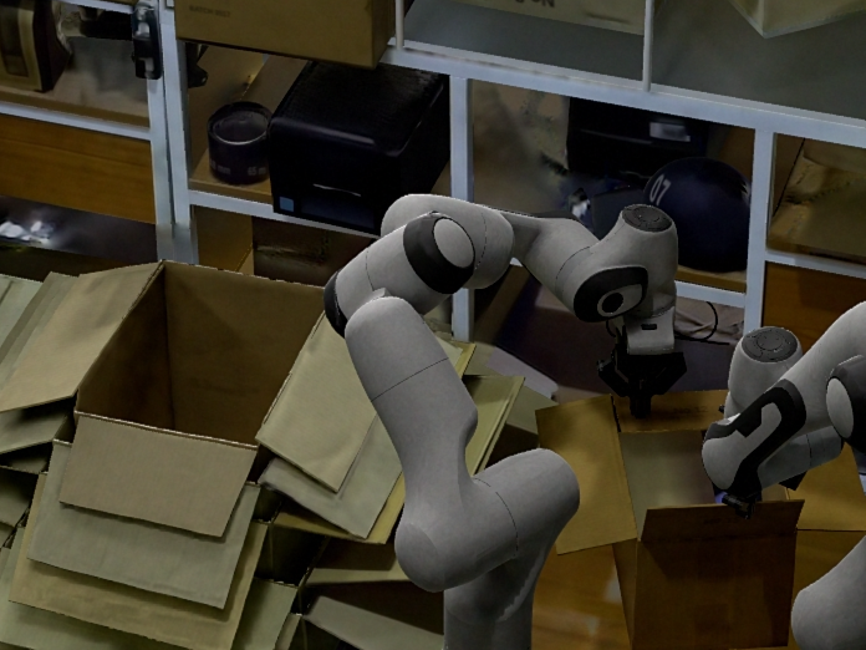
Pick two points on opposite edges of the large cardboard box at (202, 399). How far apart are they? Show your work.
Actual span ≈ 50.3 cm
Edge pixels: (17, 367), (368, 429)
Span in pixels = √((368 − 17)² + (429 − 367)²) = 356 px
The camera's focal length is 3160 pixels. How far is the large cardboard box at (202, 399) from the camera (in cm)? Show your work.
Depth = focal length × actual span ÷ span in pixels = 3160 × 50.3 ÷ 356 = 446.5 cm
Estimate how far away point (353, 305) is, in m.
3.927
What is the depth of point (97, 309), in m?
4.437
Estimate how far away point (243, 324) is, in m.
4.504
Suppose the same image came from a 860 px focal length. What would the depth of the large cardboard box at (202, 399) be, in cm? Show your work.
Depth = focal length × actual span ÷ span in pixels = 860 × 50.3 ÷ 356 = 121.5 cm
